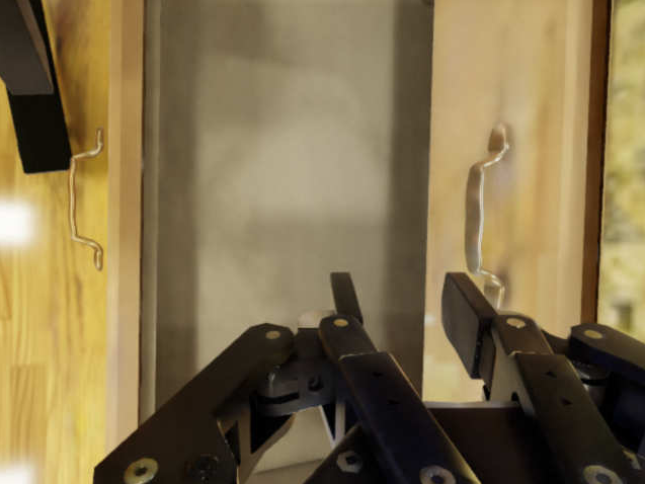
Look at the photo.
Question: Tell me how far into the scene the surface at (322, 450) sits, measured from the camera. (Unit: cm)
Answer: I'd estimate 58.7 cm.

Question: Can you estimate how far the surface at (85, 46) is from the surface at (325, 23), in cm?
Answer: Best guess: 58.1 cm.

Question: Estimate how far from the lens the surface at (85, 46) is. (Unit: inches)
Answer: Roughly 35.0 in.

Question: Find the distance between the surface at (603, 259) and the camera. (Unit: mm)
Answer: 222 mm or so.

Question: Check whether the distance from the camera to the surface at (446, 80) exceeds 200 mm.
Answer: yep

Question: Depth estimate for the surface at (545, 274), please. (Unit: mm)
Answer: It's about 268 mm away.

